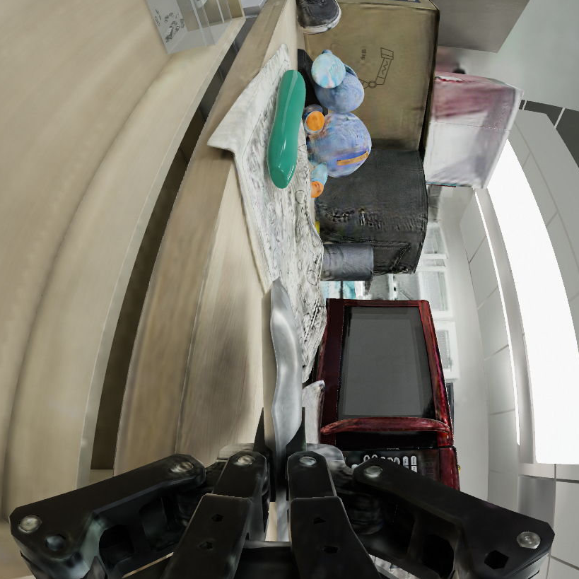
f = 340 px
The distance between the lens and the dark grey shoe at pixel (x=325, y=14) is 50.7 centimeters.
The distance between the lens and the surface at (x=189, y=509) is 8.2 centimeters.
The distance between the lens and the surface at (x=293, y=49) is 50.7 centimeters.
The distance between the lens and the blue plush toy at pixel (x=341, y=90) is 54.4 centimeters.
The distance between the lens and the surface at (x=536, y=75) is 111.8 centimeters.
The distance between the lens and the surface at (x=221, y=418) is 22.3 centimeters.
